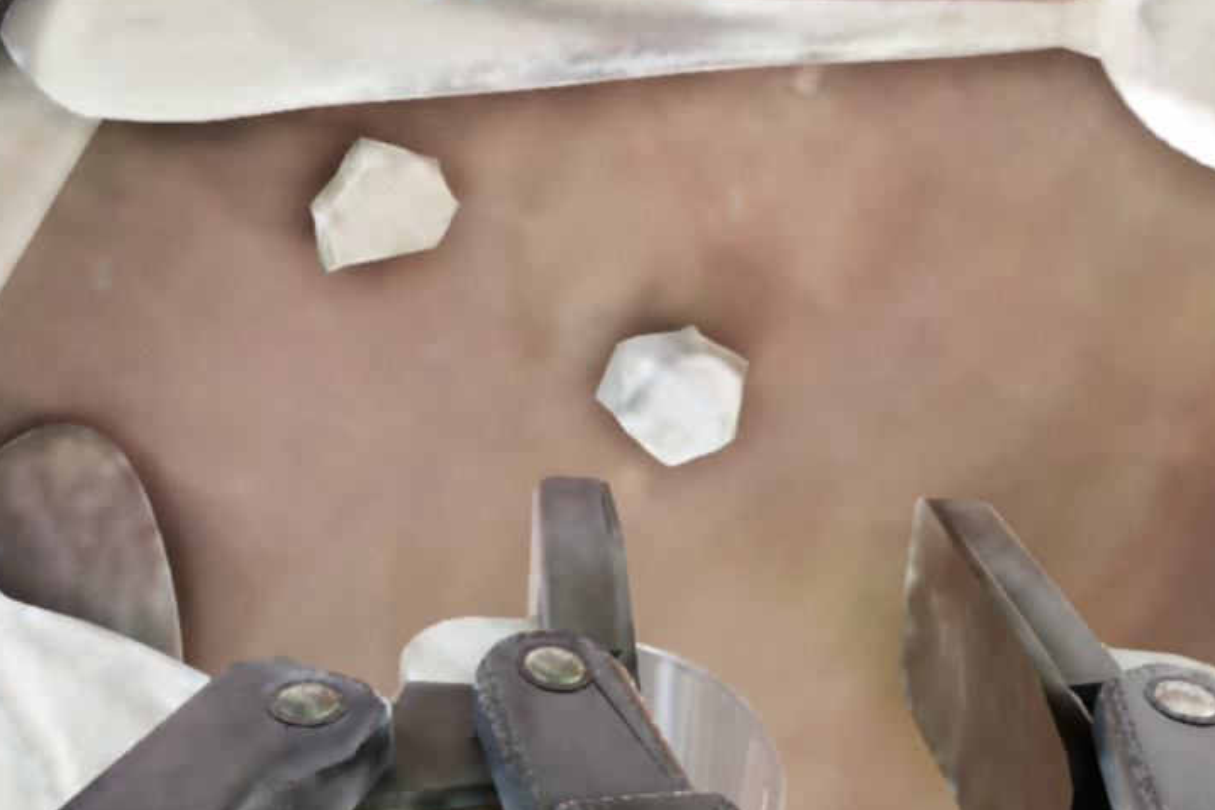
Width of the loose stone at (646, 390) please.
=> 18 millimeters.
